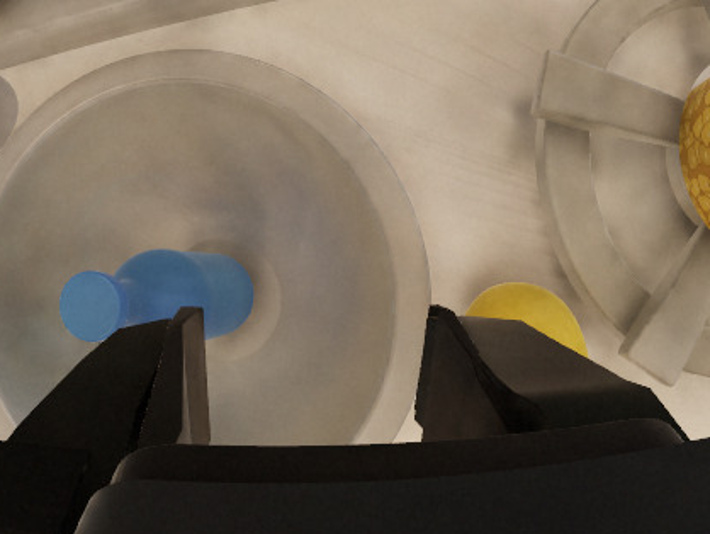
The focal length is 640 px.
Q: Along the gripper's own up/down axis, how far is pixel (x=277, y=371) from the gripper's pointing line?
A: Nudge it 7.9 cm down.
Q: How much do the fingers need to go left or right to get in line with pixel (x=277, y=371)?
A: That's 0.5 cm to the left.
Q: How much does the wrist need to advance for the fingertips to be even with pixel (x=277, y=371)?
A: Close to 12.2 cm.
